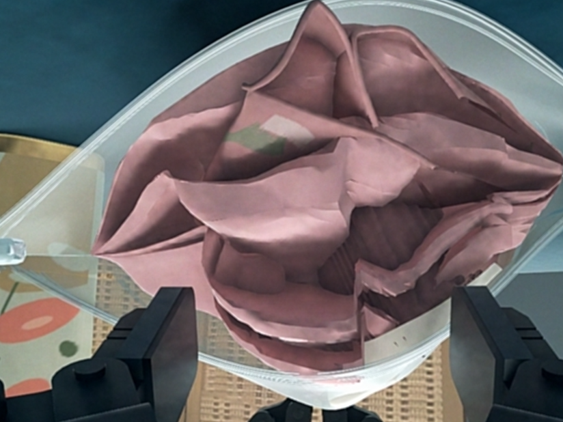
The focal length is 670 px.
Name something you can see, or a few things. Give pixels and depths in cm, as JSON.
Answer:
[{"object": "pink fabric", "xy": [320, 152], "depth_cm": 15.3}]

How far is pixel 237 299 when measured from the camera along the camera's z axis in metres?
0.16

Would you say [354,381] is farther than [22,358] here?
No

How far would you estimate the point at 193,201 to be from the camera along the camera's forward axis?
0.15 m

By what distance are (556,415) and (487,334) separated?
2.8cm

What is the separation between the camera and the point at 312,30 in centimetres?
15.0

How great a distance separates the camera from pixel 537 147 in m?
0.19

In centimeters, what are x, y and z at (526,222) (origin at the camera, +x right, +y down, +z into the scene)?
(6.7, 0.3, 18.4)

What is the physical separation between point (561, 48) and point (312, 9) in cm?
9.3

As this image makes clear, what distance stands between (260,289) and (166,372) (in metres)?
0.05

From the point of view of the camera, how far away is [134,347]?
0.12m

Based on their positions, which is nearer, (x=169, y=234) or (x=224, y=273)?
(x=224, y=273)

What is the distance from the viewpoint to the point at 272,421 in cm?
33.1

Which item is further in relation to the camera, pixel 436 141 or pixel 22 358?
pixel 22 358

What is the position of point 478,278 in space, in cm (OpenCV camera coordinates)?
(5.0, 1.7, 17.1)

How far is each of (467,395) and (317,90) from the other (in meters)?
0.07

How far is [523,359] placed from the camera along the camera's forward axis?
0.370ft

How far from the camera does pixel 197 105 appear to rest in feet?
0.50
